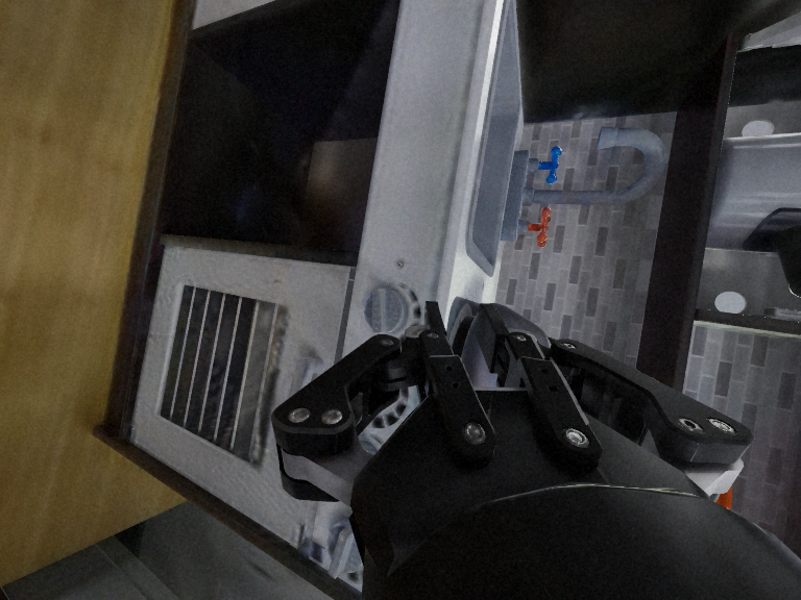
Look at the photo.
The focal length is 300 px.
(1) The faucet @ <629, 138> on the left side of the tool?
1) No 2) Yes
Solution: 1
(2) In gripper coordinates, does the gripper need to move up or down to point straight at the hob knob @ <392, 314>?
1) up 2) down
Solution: 2
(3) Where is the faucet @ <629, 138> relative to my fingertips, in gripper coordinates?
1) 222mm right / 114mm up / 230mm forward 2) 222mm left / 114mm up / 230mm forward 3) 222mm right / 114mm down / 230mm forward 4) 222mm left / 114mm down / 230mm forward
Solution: 1
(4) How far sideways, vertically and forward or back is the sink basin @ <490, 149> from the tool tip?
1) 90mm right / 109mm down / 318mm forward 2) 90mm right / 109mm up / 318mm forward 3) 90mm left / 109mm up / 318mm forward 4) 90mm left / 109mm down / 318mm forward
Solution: 2
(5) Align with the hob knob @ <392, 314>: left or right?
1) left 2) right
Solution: 1
